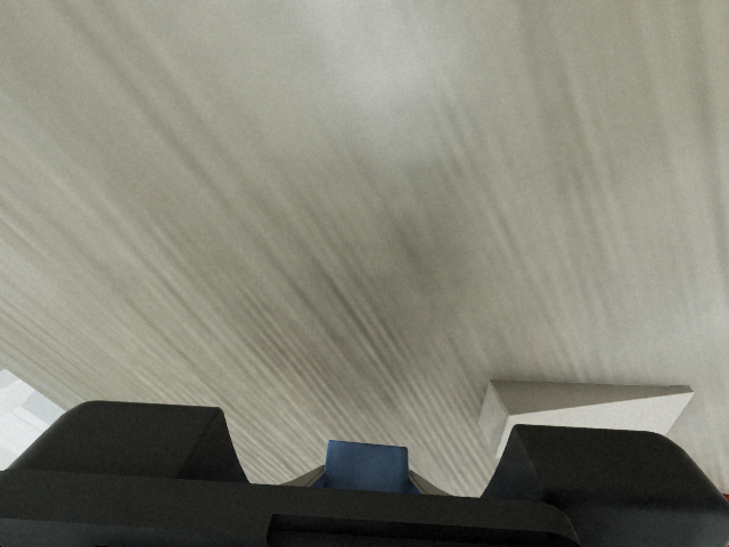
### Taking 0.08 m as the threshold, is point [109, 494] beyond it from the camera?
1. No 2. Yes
1

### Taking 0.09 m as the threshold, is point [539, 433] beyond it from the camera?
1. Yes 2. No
2

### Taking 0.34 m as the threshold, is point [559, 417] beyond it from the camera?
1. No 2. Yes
1

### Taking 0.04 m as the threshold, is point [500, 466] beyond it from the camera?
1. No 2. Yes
2

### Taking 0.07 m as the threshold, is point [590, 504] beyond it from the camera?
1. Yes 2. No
2

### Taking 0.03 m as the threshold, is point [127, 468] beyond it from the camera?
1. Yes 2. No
1

